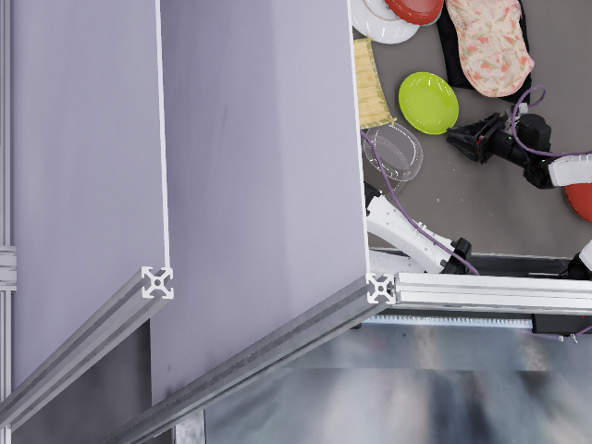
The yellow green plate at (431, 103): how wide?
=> about 0.15 m
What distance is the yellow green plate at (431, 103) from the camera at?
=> about 3.09 m
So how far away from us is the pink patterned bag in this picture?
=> about 3.14 m
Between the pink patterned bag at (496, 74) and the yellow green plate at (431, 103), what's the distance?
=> about 0.18 m
